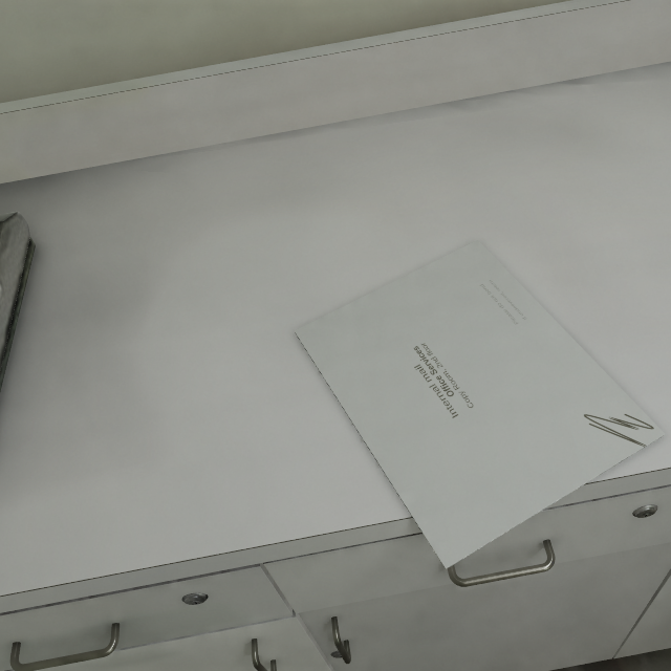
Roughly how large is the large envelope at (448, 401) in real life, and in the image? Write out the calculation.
Physical size ≈ 23.5 cm
Edge pixels: (371, 451), (563, 329)
Size in pixels = √((563 - 371)² + (451 - 329)²) = 227 px
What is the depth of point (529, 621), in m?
0.96
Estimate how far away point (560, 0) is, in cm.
91.8
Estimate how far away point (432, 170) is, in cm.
90.1
